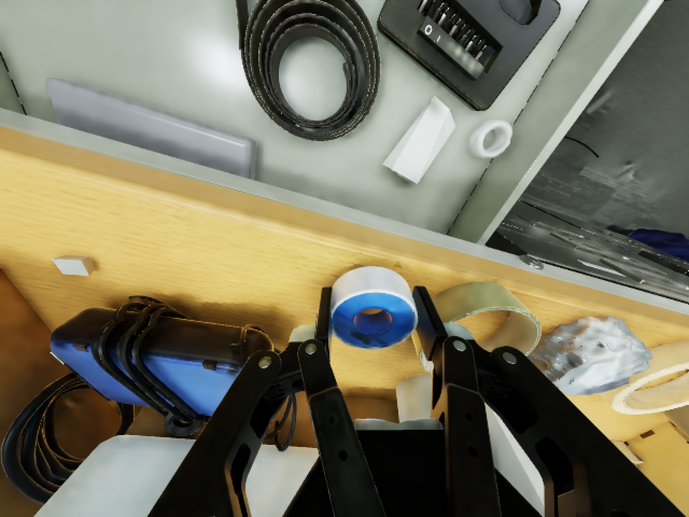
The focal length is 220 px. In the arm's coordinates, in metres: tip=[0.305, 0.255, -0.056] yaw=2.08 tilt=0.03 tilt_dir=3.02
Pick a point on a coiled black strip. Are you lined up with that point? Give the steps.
Coiled black strip: pixel (284, 27)
Going straight down, the gripper lands at: (368, 279)
Gap right in the picture ~ -0.063 m
Gap up in the picture ~ 0.159 m
Picture right, in the arm's axes = (cos(yaw), sin(yaw)) = (cos(2.08), sin(2.08)) = (-0.487, 0.873)
Picture up, in the arm's axes = (-sin(yaw), cos(yaw)) = (-0.873, -0.487)
Move = gap right * picture right + gap up * picture up = -0.063 * (-0.487, 0.873) + 0.159 * (-0.873, -0.487) = (-0.108, -0.132) m
Goal = tip + move = (0.305, 0.255) + (-0.108, -0.132) = (0.197, 0.123) m
Length of the move = sqrt((-0.108)**2 + (-0.132)**2) = 0.171 m
Lined up (within 0.02 m)? 0.171 >= 0.02, so no
